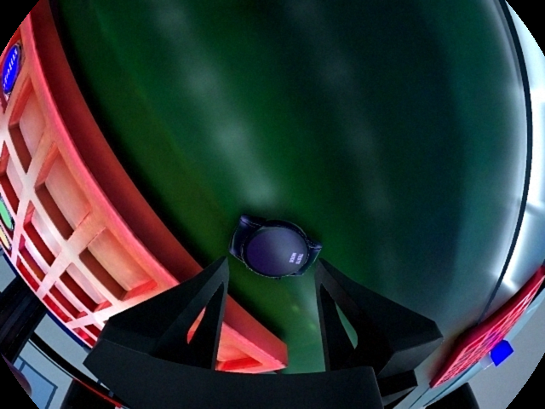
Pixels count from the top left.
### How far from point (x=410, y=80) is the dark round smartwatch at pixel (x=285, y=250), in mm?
127

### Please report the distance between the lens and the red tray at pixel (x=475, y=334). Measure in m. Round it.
0.21

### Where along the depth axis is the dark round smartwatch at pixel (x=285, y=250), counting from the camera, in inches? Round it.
5

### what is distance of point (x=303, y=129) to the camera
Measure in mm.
106

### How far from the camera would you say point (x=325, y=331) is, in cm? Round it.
9

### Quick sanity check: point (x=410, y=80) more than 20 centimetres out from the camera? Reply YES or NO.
NO

